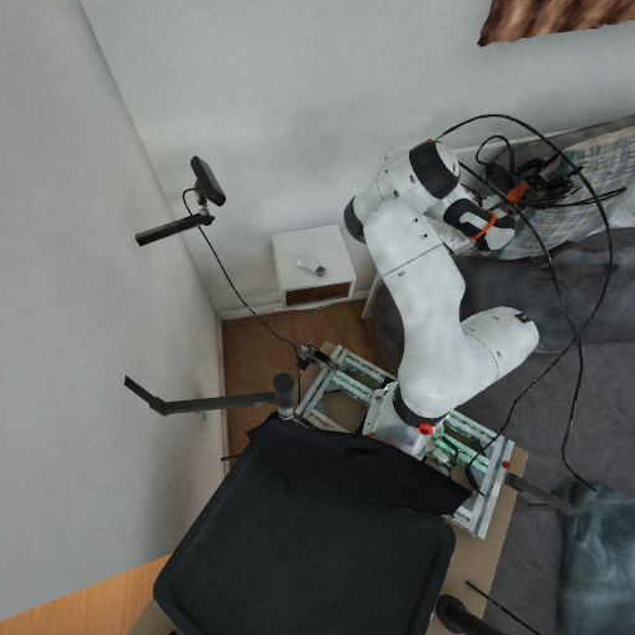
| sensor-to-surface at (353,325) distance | 191 cm |
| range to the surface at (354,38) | 89 cm |
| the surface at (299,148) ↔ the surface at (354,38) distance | 31 cm |
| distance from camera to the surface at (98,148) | 63 cm |
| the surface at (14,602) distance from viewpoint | 27 cm |
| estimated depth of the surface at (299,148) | 110 cm |
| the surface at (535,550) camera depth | 101 cm |
